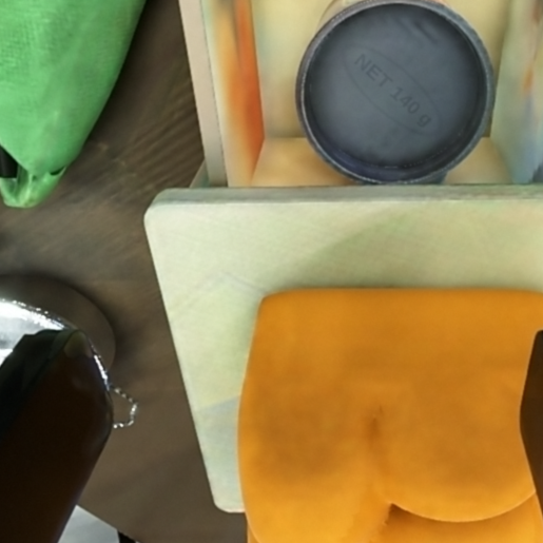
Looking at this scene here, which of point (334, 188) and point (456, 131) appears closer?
point (334, 188)

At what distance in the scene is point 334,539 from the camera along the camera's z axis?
0.459 feet

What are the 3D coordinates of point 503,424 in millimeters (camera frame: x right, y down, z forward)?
(57, 37, 131)

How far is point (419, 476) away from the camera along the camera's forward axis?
0.428 feet

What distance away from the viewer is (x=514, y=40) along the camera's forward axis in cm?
19.5

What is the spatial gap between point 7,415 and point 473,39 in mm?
154

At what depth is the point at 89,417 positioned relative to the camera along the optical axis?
9.4cm

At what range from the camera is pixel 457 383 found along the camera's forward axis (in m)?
0.139

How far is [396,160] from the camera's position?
198 mm

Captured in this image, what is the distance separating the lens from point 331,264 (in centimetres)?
16.9

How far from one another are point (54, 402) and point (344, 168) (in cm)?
13.4

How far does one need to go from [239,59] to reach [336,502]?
144 mm

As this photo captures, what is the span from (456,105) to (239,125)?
76 mm

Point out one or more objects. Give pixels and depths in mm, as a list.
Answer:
- silver metal pot [60, 301]: 324 mm

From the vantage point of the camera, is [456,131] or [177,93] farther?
[177,93]

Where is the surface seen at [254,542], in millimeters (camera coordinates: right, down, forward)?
(-3, 74, 164)

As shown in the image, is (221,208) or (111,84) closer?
(221,208)

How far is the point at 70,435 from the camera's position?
3.50 inches
